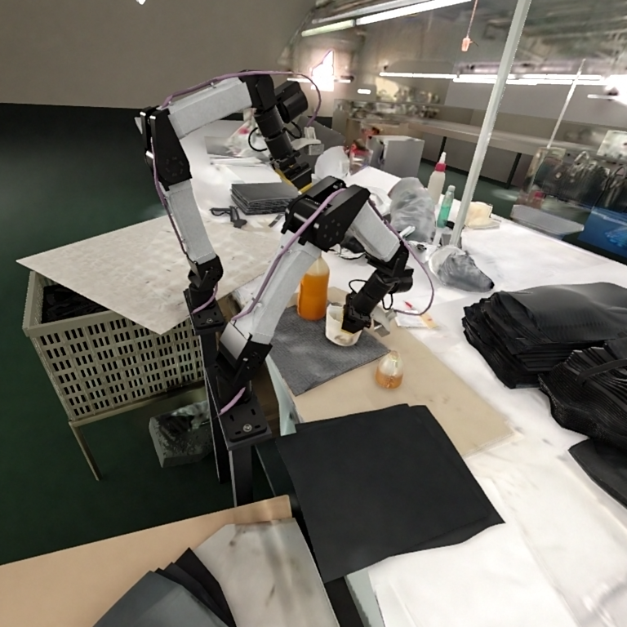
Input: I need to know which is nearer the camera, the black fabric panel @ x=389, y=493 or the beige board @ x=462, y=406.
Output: black fabric panel
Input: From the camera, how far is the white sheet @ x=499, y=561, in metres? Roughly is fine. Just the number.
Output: 0.56
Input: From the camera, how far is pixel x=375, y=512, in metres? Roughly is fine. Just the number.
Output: 0.60
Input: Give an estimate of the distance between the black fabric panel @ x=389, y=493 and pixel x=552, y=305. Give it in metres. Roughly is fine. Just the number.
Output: 0.64
